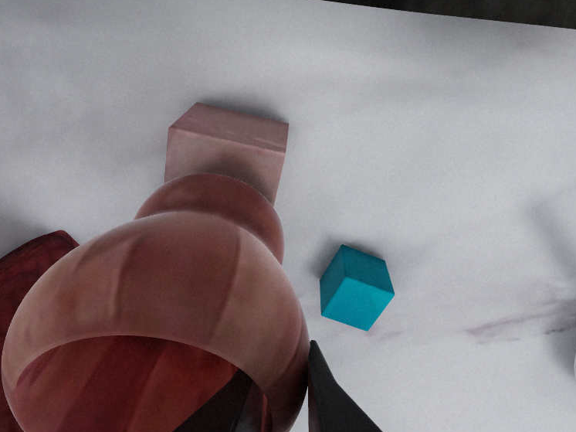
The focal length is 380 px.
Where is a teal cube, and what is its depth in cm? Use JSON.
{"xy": [369, 290], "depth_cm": 26.2}
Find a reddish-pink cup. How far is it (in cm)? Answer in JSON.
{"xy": [91, 375], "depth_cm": 14.1}
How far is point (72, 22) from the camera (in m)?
0.230
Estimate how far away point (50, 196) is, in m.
0.273
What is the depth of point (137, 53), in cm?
23.3
